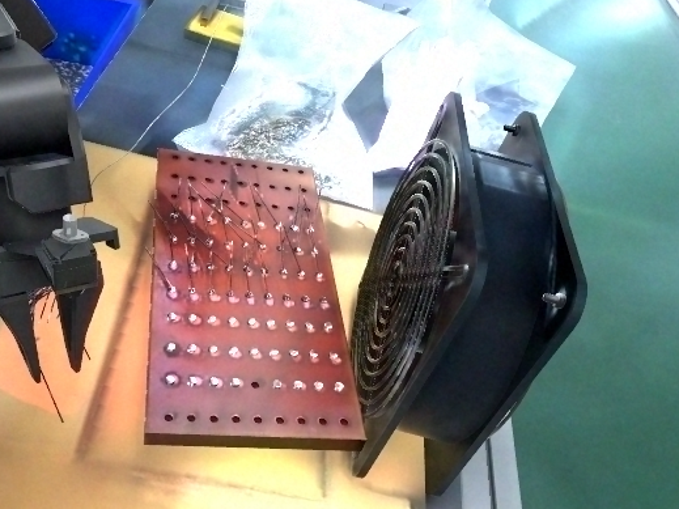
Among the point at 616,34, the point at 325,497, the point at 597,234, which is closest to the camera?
the point at 325,497

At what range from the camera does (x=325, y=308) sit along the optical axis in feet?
1.928

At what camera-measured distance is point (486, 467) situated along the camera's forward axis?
573 mm

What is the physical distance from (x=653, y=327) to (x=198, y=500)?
0.499 meters

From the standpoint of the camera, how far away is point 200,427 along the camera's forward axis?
47.3 centimetres

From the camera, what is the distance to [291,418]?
19.60 inches

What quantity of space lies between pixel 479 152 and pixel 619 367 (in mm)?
312

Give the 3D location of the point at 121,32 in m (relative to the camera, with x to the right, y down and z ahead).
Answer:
(-0.377, -0.382, 1.262)

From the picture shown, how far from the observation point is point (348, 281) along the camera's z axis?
68.4 centimetres

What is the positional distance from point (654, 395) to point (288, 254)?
0.346 m

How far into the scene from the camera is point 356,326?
613mm

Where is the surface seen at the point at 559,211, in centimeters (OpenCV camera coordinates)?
(12.6, -2.4, 46.3)

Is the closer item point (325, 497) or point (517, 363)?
point (517, 363)

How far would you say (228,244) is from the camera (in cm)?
61.4

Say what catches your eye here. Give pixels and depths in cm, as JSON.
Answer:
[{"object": "black fan", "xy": [459, 249], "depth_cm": 43.7}, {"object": "clear plastic bag", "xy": [272, 122], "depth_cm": 82.5}, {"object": "red perforated board", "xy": [263, 284], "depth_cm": 59.0}]

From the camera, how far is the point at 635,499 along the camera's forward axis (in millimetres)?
599

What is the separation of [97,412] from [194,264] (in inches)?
5.61
